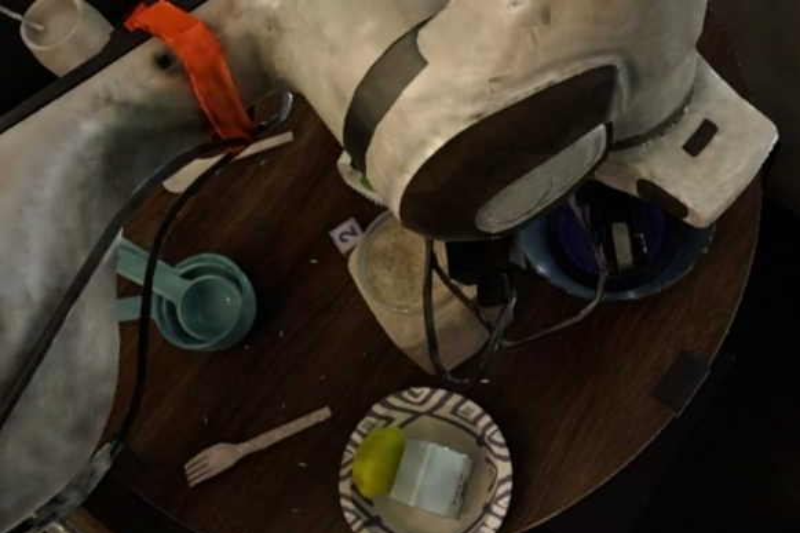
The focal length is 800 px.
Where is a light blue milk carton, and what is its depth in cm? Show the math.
Pixel: (431, 478)
Edges: (423, 510), (443, 447)
Size in pixels = √((443 − 423)² + (510 − 447)²) = 66 px
True size ≈ 5.1 cm
Depth = focal length × true size ÷ size in pixels = 800 × 5.1 ÷ 66 = 61.8 cm
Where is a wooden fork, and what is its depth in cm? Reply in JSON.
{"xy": [227, 453], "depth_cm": 74.2}
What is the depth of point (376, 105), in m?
0.33
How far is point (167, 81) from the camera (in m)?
0.35
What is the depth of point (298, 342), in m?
0.78
